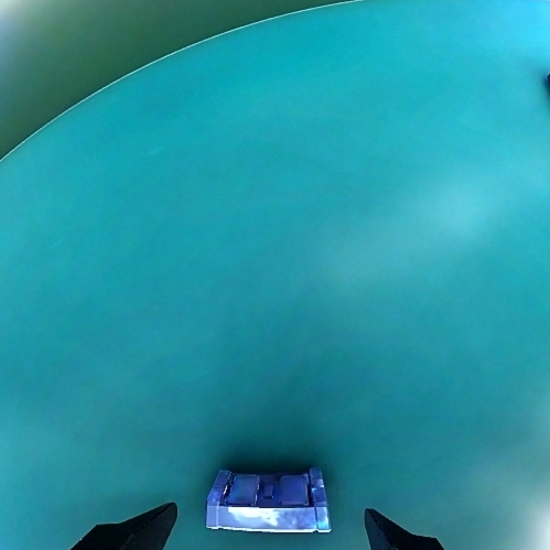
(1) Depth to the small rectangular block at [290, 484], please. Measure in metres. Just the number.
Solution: 0.111
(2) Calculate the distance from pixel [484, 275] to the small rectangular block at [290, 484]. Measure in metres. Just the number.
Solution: 0.124
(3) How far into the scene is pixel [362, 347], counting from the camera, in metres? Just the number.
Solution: 0.130
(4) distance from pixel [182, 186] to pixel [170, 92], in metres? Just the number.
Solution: 0.060
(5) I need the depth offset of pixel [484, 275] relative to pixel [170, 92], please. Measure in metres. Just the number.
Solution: -0.022
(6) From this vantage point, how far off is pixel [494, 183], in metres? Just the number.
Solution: 0.139
